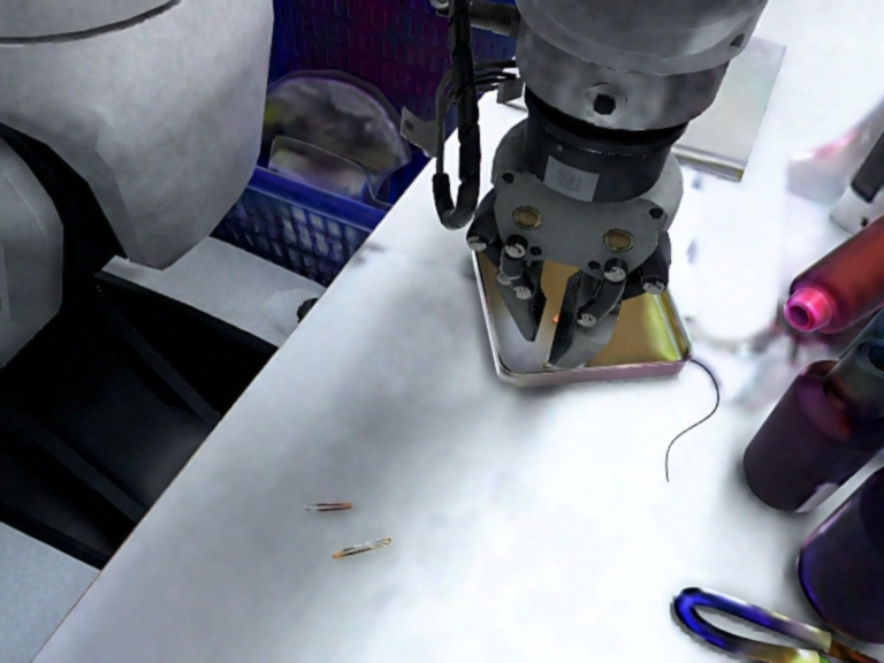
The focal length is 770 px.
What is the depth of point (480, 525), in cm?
38.5
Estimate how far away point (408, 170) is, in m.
1.409
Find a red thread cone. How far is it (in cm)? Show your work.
Pixel: (824, 288)
Edge pixels: (825, 254), (868, 314)
Span in pixels = sqrt((868 - 825)^2 + (314 - 254)^2) = 74 px
True span: about 4.4 cm
Depth = focal length * true span / span in pixels = 770 * 4.4 / 74 = 45.8 cm
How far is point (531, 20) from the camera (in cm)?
25.0
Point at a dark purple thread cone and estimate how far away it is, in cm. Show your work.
Pixel: (814, 406)
Edge pixels: (790, 385), (863, 466)
Span in pixels = sqrt((863 - 790)^2 + (466 - 385)^2) = 109 px
True span: about 4.8 cm
Depth = focal length * true span / span in pixels = 770 * 4.8 / 109 = 33.9 cm
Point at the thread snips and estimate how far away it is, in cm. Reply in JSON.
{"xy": [756, 615], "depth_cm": 35.8}
